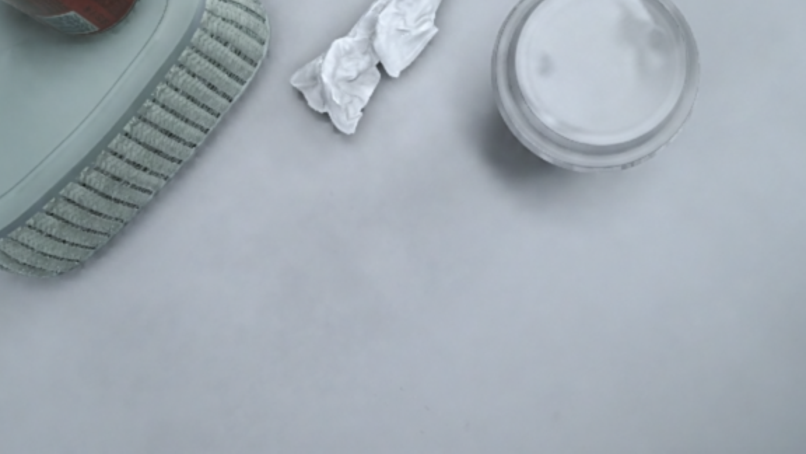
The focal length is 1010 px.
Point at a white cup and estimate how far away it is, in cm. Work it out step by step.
Pixel: (620, 95)
Opposite edges: (491, 71), (700, 71)
Apparent span = 700 − 491 = 209 px
Real span ≈ 9.1 cm
Distance = focal length × real span / apparent span = 1010 × 9.1 / 209 = 44.0 cm
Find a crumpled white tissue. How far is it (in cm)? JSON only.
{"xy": [356, 59], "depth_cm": 56.4}
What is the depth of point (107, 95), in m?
0.483
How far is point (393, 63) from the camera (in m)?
0.565
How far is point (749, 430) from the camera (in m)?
0.537
